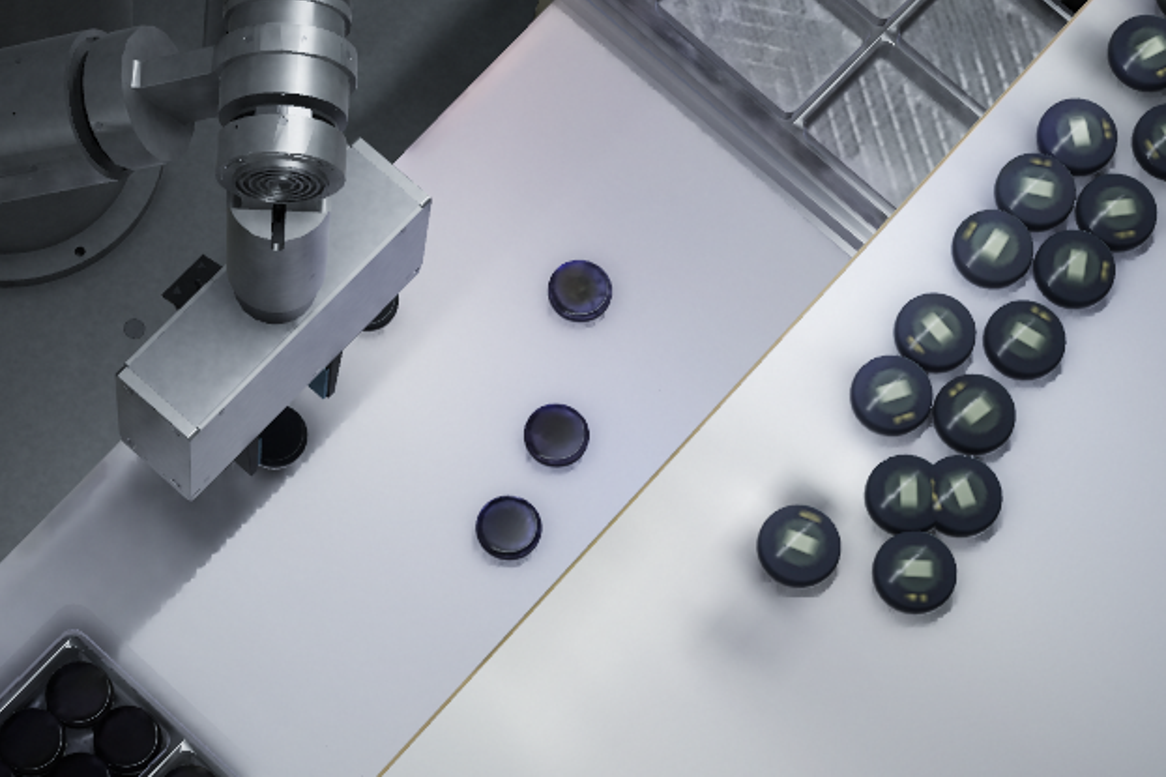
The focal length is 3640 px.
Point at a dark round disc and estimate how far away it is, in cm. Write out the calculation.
Location: (1043, 205)
Opposite edges: (1003, 167), (1068, 213)
Apparent size = √((1068 - 1003)² + (213 - 167)²) = 80 px
Real size ≈ 3.1 cm
Depth = focal length · real size / apparent size = 3640 · 3.1 / 80 = 141.1 cm
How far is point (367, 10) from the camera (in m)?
2.270
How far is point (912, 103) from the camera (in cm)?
182.4
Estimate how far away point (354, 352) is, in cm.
177.1
